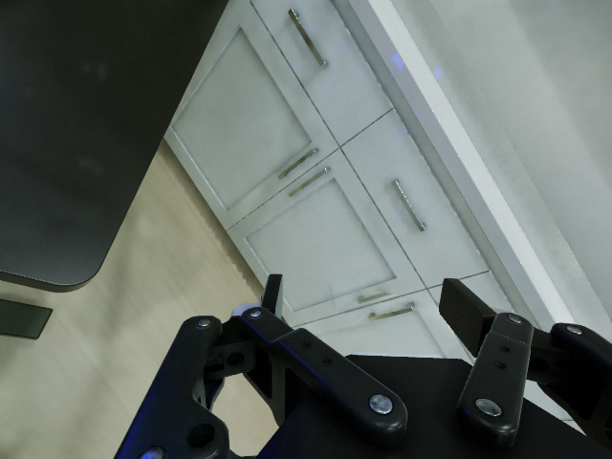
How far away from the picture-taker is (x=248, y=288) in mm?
1228

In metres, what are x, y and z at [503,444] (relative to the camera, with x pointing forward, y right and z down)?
(0.062, 0.043, 0.047)

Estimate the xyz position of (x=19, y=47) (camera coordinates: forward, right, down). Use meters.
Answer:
(0.243, -0.244, -0.155)

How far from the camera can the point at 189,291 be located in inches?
40.96

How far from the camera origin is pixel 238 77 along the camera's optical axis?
2.846ft

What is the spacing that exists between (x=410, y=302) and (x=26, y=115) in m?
0.891

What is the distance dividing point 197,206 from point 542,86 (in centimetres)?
138.0

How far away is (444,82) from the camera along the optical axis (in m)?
1.125

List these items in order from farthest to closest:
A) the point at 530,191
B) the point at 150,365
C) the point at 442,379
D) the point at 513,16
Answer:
the point at 530,191 → the point at 513,16 → the point at 150,365 → the point at 442,379

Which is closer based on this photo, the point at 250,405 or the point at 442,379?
the point at 442,379

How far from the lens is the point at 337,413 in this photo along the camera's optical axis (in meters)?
0.072

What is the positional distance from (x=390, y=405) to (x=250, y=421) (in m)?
1.155

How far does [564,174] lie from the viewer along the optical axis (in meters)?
1.073

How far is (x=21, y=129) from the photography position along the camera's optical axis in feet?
0.720

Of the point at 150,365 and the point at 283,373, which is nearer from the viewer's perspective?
the point at 283,373

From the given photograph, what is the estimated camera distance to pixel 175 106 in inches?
13.28

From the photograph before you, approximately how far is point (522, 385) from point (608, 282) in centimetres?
157.1
